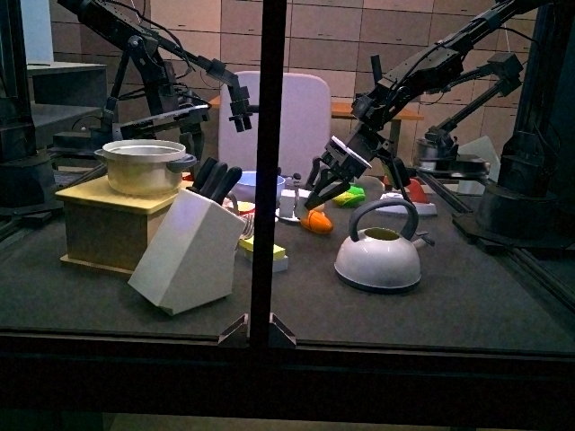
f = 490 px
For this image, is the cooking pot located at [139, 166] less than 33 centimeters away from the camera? no
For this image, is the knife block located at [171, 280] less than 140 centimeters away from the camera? yes
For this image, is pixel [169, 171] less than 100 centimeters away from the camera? yes
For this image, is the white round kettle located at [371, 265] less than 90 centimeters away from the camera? yes
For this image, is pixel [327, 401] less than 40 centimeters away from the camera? no
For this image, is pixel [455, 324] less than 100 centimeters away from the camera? yes
